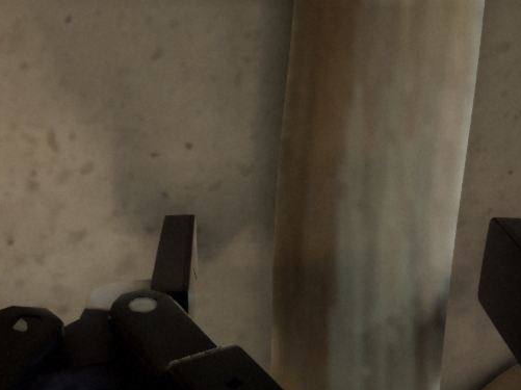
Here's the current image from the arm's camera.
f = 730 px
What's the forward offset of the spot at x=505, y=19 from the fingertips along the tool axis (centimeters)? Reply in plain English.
Roughly 1.5 cm.
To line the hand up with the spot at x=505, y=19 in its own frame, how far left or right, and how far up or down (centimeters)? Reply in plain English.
Go 3.8 cm right and 4.9 cm up.
